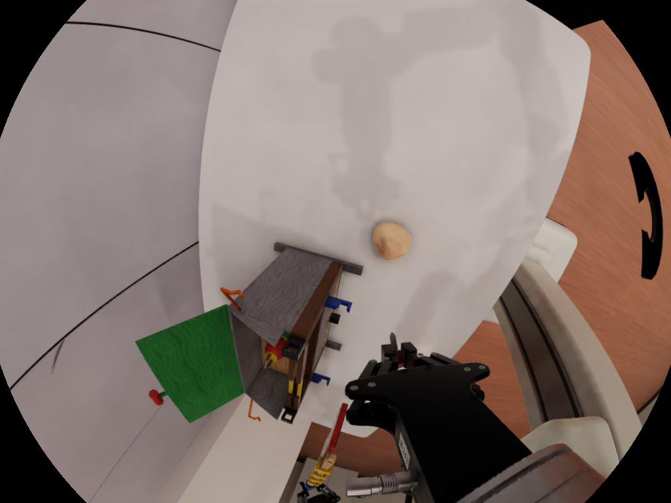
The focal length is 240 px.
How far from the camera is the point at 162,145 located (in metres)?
0.291

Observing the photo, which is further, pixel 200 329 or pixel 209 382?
pixel 209 382

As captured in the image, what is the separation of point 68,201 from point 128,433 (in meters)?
0.545

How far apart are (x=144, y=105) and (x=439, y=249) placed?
0.489m

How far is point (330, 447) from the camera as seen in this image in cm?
22.1

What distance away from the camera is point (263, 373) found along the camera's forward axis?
1.320ft

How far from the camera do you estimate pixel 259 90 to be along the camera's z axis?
315 millimetres

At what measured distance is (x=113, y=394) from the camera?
277mm

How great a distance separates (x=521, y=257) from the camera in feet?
1.043

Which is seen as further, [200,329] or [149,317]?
[149,317]

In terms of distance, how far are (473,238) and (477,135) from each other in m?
0.153

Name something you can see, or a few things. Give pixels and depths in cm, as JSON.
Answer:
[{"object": "wooden structure", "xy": [305, 285], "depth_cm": 32.7}]

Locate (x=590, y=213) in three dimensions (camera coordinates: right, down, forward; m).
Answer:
(1.333, -0.197, 0.765)

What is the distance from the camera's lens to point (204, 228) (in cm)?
46.0

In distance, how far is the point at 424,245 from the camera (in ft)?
1.173

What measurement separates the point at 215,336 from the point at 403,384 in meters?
0.238

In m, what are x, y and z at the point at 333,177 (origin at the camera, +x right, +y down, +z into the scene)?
(-0.003, -0.110, 0.350)

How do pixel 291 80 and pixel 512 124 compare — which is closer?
pixel 512 124
